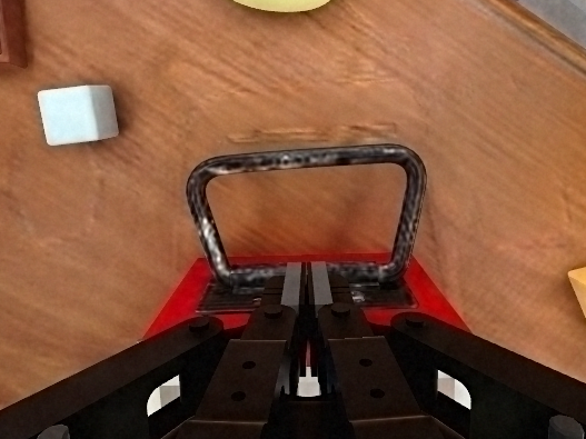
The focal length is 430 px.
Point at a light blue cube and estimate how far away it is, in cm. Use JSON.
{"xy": [96, 113], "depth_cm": 19.6}
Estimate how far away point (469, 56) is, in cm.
21.2
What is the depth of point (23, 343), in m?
0.237
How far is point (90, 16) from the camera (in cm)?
21.0
